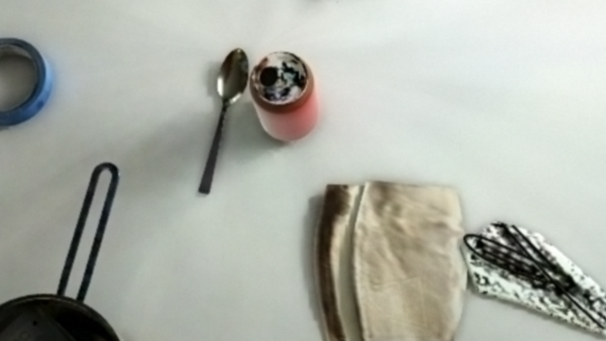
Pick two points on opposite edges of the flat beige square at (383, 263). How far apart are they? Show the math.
Actual size ≈ 15.5 cm
Edges: (314, 263), (464, 263)
Apparent size = 464 − 314 = 150 px
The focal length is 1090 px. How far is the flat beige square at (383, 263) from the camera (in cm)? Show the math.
Depth = focal length × actual size ÷ apparent size = 1090 × 15.5 ÷ 150 = 112.6 cm
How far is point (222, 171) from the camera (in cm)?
117.2
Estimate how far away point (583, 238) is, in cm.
114.1
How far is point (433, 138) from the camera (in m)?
1.18
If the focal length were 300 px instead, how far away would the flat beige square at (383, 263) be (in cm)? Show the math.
Depth = focal length × actual size ÷ apparent size = 300 × 15.5 ÷ 150 = 31.0 cm
